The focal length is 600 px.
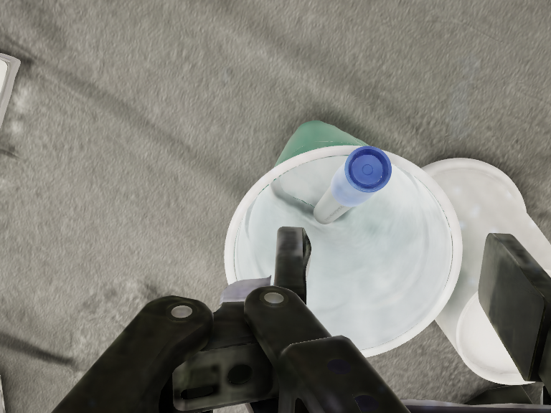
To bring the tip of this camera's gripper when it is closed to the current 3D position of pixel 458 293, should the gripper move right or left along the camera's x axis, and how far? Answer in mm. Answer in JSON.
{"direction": "right", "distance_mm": 48}

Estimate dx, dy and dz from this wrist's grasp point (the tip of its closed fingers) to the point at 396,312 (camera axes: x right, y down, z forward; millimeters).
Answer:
(22, 34, 103)

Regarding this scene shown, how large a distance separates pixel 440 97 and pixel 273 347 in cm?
27.1

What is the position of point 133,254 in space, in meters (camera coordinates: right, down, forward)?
(-0.091, 0.031, 0.383)

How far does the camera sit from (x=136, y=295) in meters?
0.393

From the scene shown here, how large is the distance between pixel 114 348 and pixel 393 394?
0.048 metres

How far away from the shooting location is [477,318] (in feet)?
0.878

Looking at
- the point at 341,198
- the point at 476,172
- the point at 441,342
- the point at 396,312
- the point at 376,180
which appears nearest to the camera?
the point at 376,180

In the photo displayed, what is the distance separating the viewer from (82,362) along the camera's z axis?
41.1cm

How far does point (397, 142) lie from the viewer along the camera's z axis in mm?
352

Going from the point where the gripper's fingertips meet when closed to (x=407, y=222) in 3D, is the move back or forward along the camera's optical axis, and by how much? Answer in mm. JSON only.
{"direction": "forward", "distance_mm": 129}

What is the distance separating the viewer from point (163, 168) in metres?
0.361

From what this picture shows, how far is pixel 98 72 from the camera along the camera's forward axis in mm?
342

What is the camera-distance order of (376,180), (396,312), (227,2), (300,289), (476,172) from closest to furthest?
(300,289)
(376,180)
(396,312)
(227,2)
(476,172)

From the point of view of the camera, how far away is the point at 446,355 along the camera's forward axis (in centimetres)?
41.0

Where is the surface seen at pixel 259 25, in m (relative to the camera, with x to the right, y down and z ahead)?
(-0.009, -0.100, 0.329)

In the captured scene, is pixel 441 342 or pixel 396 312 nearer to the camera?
pixel 396 312

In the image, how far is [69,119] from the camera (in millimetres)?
351

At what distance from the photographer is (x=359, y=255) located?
1.077 ft

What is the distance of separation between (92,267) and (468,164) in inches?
9.58

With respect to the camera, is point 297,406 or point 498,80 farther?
point 498,80

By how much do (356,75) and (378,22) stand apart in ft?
0.102

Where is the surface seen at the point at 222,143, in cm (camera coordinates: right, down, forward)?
(-3.2, -3.8, 35.5)

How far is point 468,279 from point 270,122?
148 millimetres

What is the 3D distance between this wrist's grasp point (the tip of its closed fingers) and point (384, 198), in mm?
167

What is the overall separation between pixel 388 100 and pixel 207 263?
0.497 feet

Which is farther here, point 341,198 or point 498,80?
point 498,80
